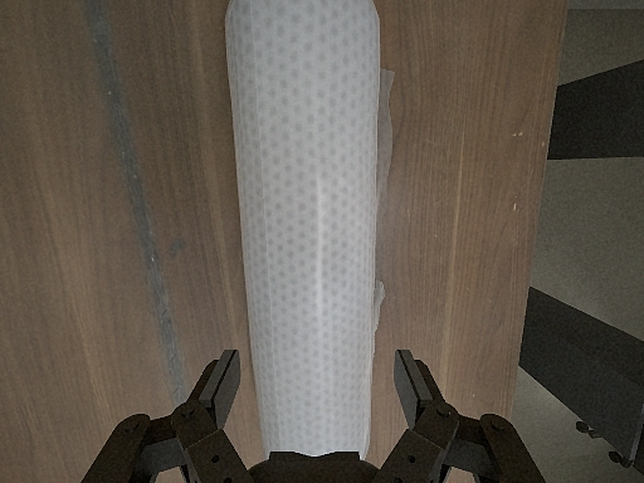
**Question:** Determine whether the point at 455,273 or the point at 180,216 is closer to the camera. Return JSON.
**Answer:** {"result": "point at 180,216"}

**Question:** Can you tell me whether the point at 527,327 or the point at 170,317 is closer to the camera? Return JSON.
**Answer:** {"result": "point at 170,317"}

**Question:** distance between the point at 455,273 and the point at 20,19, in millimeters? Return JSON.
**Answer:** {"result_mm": 522}

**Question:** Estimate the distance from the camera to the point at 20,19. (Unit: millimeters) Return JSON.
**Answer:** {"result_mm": 269}

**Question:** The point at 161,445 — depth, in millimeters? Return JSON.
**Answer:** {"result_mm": 110}

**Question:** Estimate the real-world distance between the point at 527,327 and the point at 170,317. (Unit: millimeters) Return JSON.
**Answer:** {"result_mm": 766}

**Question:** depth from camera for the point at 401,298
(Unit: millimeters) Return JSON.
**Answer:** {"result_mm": 379}

